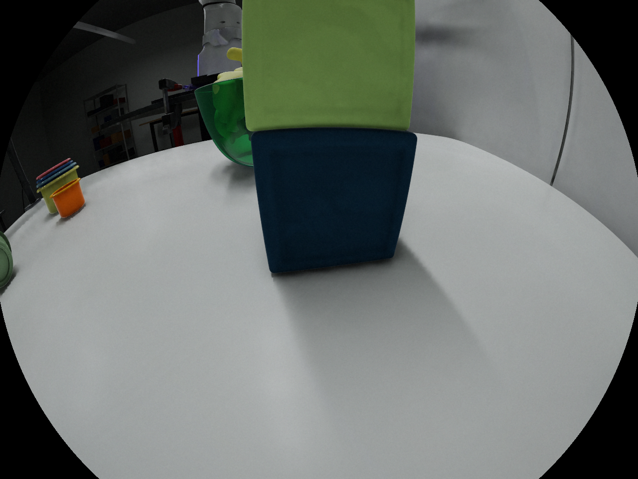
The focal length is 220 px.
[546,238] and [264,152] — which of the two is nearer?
[264,152]

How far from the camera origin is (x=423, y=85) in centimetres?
56.0

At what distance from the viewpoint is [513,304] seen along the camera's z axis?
71 millimetres

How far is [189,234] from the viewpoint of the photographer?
114mm

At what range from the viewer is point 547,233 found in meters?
0.119

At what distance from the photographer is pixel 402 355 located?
6.0 centimetres

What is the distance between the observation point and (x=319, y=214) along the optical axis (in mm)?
78

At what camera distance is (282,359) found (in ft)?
0.197

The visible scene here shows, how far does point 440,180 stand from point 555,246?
0.126 metres

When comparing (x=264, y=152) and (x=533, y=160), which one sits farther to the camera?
(x=533, y=160)

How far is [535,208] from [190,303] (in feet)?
0.977

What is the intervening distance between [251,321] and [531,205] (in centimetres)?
27.8

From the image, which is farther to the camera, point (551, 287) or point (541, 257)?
point (541, 257)

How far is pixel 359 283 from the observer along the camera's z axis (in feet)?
0.284

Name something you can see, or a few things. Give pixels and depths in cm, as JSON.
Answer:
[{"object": "dark blue cube", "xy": [304, 217], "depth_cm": 7.7}, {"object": "orange cup", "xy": [73, 202], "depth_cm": 14.3}]

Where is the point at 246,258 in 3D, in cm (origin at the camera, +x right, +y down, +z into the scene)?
(-3.3, 0.9, 9.8)

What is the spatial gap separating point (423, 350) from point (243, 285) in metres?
0.070

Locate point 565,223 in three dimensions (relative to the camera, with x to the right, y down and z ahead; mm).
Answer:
(270, -17, 137)
